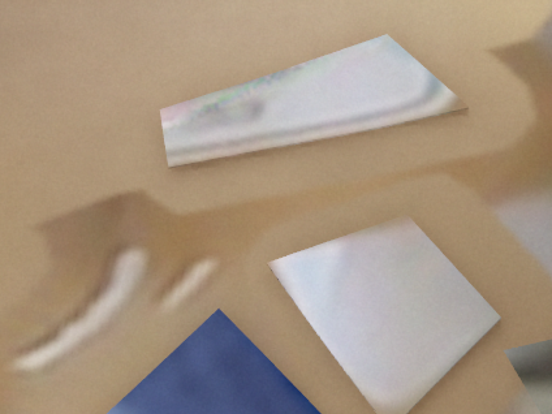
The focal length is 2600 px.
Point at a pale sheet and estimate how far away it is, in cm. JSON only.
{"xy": [246, 111], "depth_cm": 69.5}
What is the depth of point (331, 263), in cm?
67.0
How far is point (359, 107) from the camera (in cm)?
69.2
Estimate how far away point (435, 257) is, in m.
0.669
